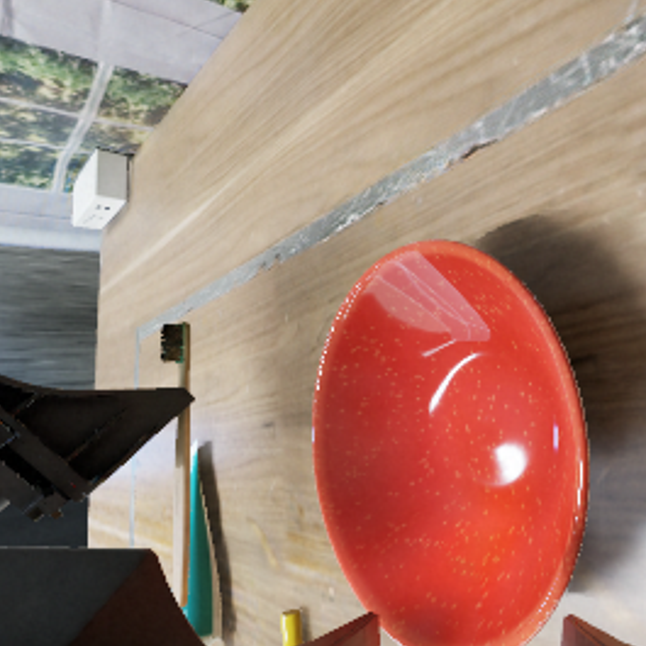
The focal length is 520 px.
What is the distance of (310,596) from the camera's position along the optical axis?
0.388 m

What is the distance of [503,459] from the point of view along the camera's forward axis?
9.10 inches

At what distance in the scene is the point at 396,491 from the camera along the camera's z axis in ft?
0.884

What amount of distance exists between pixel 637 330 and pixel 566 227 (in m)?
0.058

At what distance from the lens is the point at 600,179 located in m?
0.194

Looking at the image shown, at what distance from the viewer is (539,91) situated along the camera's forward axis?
22.4 centimetres

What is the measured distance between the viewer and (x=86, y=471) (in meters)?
0.386

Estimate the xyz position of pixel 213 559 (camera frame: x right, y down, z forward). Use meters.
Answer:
(-0.073, 0.200, 0.517)

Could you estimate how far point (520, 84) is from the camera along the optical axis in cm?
23.5

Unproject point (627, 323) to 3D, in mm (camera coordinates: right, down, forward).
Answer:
(125, 0, 182)

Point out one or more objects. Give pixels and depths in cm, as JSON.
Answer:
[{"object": "wooden brush", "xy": [184, 418], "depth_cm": 41.6}, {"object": "white power outlet box", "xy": [110, 188], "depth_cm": 86.7}, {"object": "red bowl", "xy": [396, 413], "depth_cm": 27.9}]

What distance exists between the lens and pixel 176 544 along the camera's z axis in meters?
0.408
